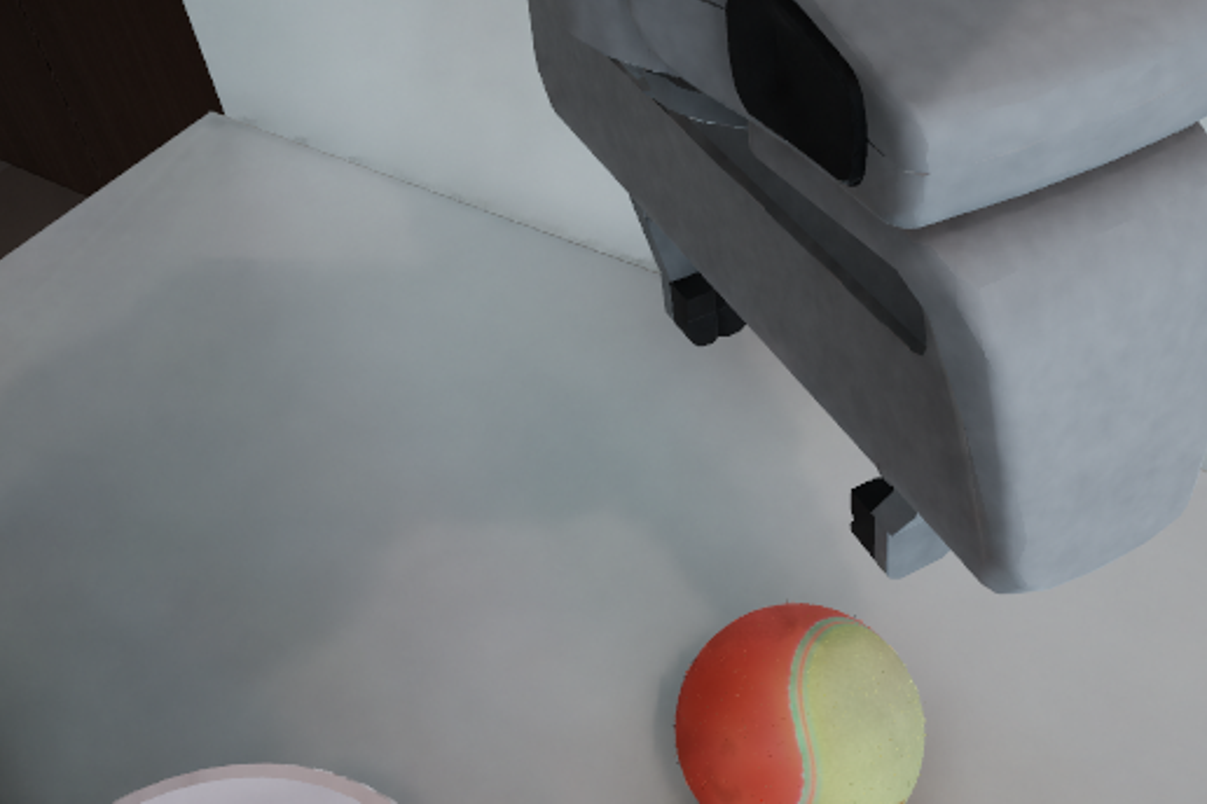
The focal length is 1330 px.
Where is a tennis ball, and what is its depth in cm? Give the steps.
Position in the image: (819, 735)
Endpoints: (678, 701), (918, 701)
Apparent span = 918 - 678 = 240 px
True span ≈ 6.1 cm
Distance from the camera = focal length · true span / apparent span = 1330 · 6.1 / 240 = 33.8 cm
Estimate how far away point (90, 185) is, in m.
1.916
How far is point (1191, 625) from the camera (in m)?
0.402
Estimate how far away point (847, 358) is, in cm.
23.8
